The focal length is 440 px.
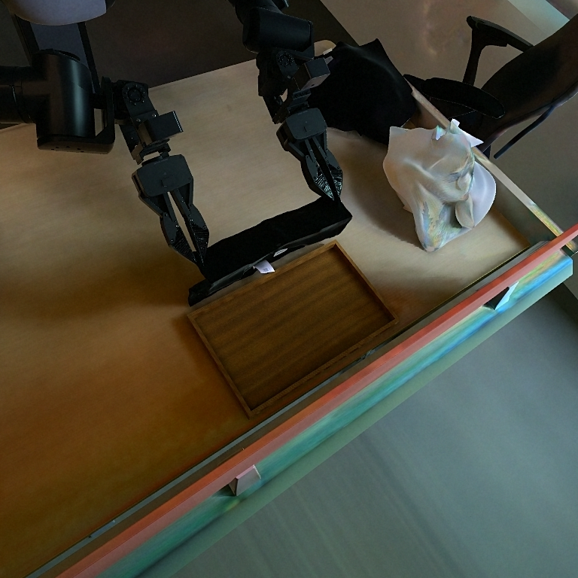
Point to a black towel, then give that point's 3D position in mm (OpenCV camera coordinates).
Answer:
[246,249], at (-75, -69, 771)

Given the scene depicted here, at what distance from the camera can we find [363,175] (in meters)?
1.183

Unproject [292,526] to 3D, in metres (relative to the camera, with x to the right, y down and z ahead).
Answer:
(0.011, 0.771, 1.427)

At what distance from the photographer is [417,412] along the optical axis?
5.504 feet

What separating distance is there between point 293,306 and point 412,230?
0.396 metres

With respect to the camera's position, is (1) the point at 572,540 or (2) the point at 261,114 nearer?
(2) the point at 261,114

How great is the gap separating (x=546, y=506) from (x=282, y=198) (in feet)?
4.848

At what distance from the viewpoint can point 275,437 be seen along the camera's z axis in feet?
1.516

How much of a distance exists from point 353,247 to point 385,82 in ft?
1.701

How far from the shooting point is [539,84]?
4.376ft

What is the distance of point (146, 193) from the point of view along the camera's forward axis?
0.670 m

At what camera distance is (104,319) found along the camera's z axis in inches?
34.66

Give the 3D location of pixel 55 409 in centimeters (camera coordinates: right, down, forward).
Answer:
(-42.0, 21.7, 78.9)

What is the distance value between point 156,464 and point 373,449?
1.010 m

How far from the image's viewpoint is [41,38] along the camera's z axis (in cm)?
105.4

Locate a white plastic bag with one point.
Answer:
(454, 190)

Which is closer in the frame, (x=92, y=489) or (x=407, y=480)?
(x=92, y=489)

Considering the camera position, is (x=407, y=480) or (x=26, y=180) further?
(x=407, y=480)

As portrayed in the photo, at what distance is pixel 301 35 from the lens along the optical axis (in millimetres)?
839

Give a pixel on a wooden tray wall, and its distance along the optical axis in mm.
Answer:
(211, 354), 858 mm
